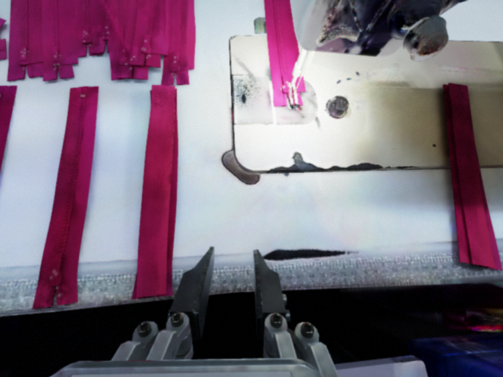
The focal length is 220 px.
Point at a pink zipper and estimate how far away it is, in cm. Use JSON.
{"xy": [82, 99], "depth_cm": 23.3}
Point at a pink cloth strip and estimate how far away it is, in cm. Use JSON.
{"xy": [469, 169], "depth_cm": 22.9}
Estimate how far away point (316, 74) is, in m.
0.266
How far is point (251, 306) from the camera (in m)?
0.879
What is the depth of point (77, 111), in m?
0.228
